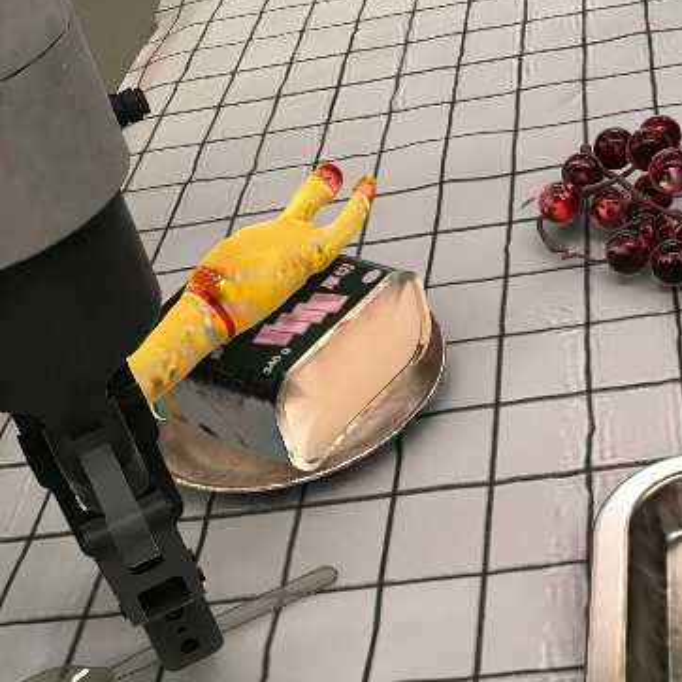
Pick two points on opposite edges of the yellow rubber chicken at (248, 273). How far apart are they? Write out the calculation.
Actual size ≈ 3.4 cm
Endpoints: (223, 241), (275, 308)
Apparent size = sqrt((275 - 223)^2 + (308 - 241)^2) = 85 px
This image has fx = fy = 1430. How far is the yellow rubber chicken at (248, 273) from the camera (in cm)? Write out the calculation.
Depth = focal length * actual size / apparent size = 1430 * 3.4 / 85 = 57.2 cm
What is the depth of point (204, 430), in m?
0.593
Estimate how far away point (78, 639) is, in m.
0.523
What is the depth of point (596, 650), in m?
0.440
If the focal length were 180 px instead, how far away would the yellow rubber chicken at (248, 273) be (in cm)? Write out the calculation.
Depth = focal length * actual size / apparent size = 180 * 3.4 / 85 = 7.2 cm
